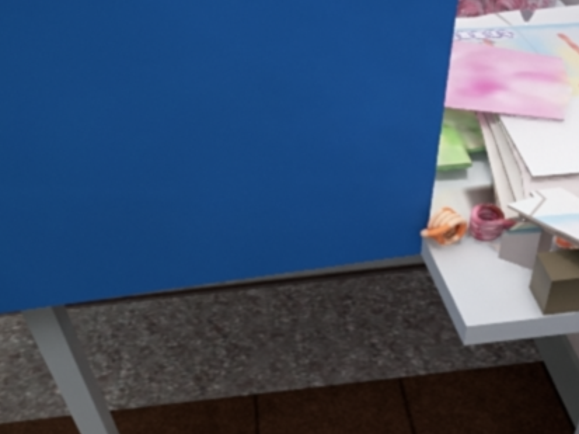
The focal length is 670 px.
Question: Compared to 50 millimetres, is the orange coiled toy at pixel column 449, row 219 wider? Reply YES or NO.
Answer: NO

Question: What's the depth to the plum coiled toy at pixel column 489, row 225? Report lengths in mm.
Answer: 665

